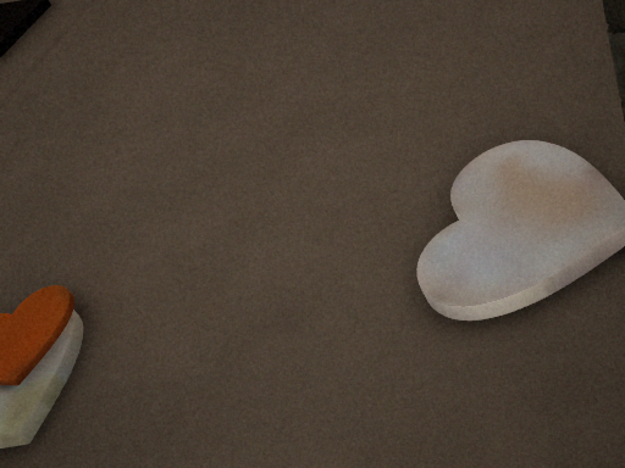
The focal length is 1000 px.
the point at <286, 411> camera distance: 37.3 cm
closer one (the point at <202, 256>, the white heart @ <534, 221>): the white heart @ <534, 221>
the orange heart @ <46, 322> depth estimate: 45.5 cm
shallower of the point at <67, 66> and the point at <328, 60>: the point at <328, 60>
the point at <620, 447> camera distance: 30.4 cm
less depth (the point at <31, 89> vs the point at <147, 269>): the point at <147, 269>
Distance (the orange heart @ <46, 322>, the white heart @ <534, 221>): 22.2 cm
